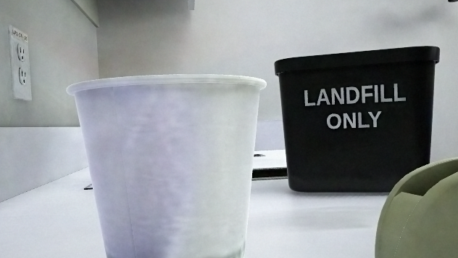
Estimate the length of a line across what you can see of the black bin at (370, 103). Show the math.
Actual span ≈ 17.0 cm
Edges: (283, 129), (432, 116)
Apparent span = √((432 − 283)² + (129 − 116)²) = 150 px
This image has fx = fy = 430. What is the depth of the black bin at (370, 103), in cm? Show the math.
Depth = focal length × actual span ÷ apparent span = 430 × 17.0 ÷ 150 = 48.7 cm
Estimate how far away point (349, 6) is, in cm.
141.6
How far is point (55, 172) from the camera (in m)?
0.797
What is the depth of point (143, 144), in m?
0.162
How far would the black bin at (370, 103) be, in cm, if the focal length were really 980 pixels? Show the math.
Depth = focal length × actual span ÷ apparent span = 980 × 17.0 ÷ 150 = 111.1 cm
